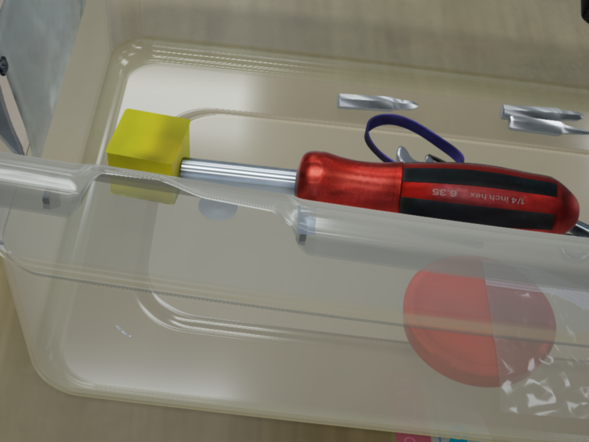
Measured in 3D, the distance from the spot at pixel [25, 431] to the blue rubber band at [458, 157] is 226 millimeters.
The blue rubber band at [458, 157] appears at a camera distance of 496 millimeters.
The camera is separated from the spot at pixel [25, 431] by 386 millimeters.
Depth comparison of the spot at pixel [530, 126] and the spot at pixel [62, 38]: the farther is the spot at pixel [530, 126].
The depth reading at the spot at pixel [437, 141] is 504 millimeters.
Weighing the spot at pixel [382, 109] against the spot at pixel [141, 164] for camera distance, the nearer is the spot at pixel [141, 164].
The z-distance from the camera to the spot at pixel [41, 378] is 402 millimeters.
